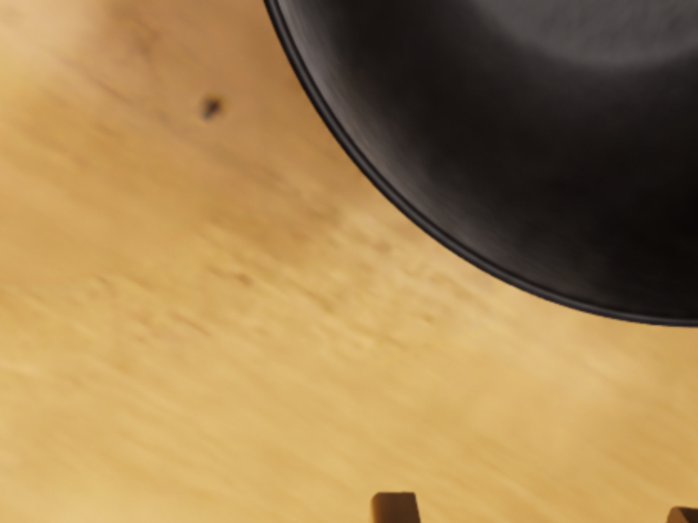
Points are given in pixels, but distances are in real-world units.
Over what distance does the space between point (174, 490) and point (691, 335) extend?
15.7cm

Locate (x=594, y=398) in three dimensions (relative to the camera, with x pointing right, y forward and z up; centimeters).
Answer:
(7.2, 34.1, -4.1)

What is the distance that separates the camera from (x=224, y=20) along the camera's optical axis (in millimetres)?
295

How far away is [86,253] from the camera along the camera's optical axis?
0.308 metres

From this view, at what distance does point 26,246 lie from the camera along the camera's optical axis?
30.5 cm

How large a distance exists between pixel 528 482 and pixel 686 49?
0.475ft

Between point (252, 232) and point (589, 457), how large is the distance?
0.407 ft

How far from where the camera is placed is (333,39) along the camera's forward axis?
0.217 m

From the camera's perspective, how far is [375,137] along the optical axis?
209 millimetres

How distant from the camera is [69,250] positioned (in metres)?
0.307

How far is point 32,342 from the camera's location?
1.026 ft

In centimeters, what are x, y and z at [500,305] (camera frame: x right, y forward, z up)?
(4.3, 32.8, -1.3)

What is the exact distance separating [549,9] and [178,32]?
0.318 feet

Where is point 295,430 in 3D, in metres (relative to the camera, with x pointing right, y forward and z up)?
(-0.016, 0.331, -0.049)

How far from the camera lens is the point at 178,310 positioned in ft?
1.036

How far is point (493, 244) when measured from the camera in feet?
0.686

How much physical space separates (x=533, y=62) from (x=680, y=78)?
3.2 cm
